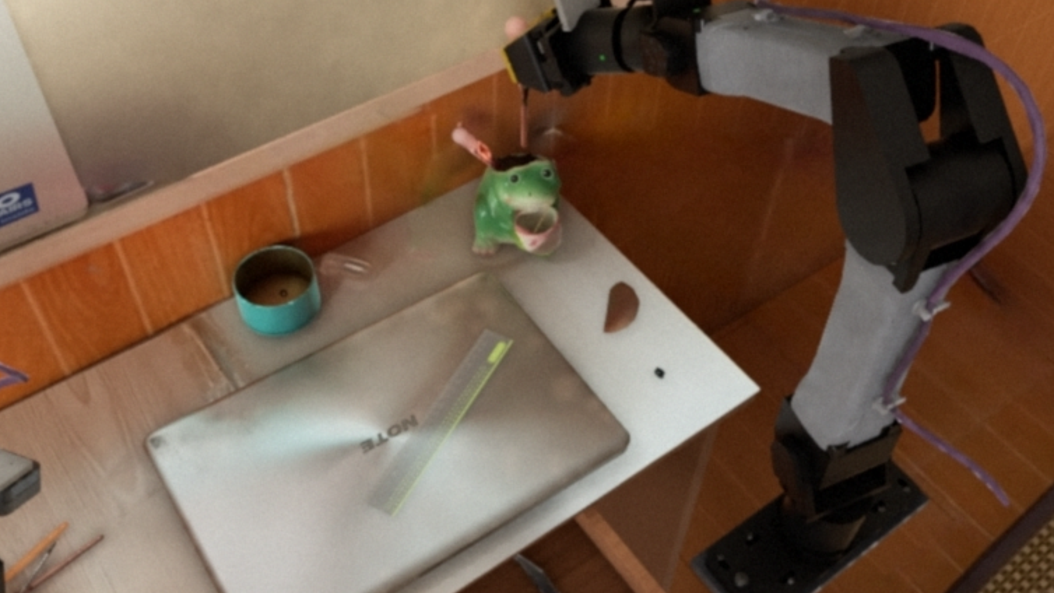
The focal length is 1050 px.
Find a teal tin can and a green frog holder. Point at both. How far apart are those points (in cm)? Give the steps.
Teal tin can: pixel (252, 277), depth: about 105.2 cm
Green frog holder: pixel (508, 211), depth: about 107.7 cm
Offset in the image plane: about 26.4 cm
Depth offset = 107.7 - 105.2 = 2.5 cm
Distance = sqrt(offset in the image plane^2 + depth offset^2) = sqrt(26.4^2 + 2.5^2) = 26.5 cm
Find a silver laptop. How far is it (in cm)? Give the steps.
Pixel: (343, 420)
Edge pixels: (200, 557), (551, 342)
Span in pixels = sqrt((551 - 200)^2 + (557 - 342)^2) = 412 px
True span: about 36.1 cm
Distance = focal length * true span / span in pixels = 1050 * 36.1 / 412 = 92.0 cm
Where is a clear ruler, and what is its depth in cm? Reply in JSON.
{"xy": [448, 410], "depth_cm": 94.7}
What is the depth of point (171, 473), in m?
0.898
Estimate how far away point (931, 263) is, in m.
0.642
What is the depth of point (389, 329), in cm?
100.7
